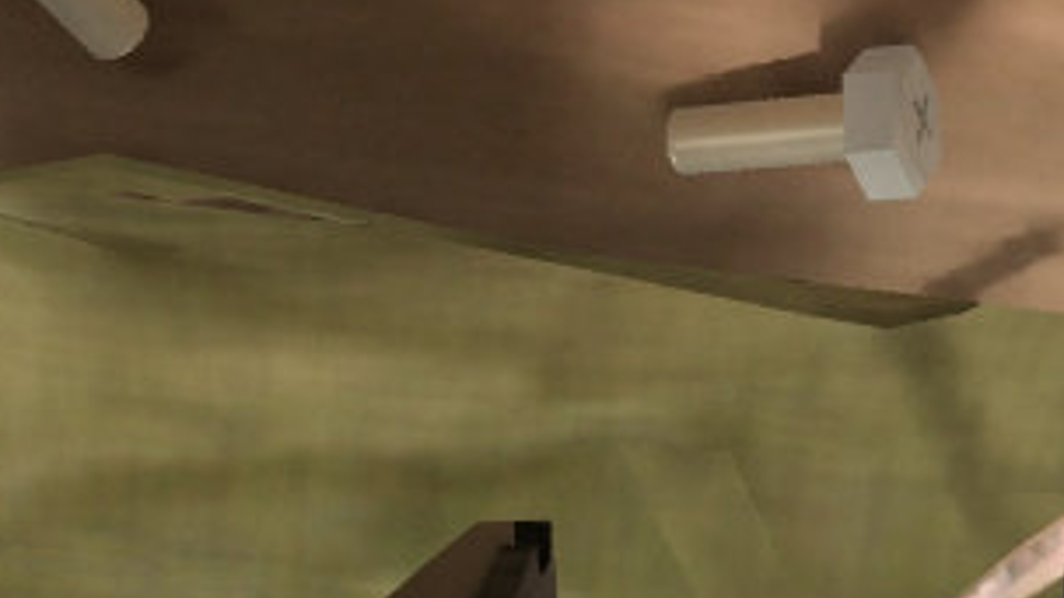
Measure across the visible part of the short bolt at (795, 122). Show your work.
True size ≈ 2.0 cm
Edges: (665, 122), (940, 122)
Size in pixels = 940 − 665 = 275 px
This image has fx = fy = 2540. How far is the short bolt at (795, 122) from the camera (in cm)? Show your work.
Distance = focal length × true size / size in pixels = 2540 × 2.0 / 275 = 18.5 cm
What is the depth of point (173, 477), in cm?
23.4
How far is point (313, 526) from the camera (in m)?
0.238
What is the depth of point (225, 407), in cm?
23.0
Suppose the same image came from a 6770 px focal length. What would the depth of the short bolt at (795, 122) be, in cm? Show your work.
Distance = focal length × true size / size in pixels = 6770 × 2.0 / 275 = 49.2 cm
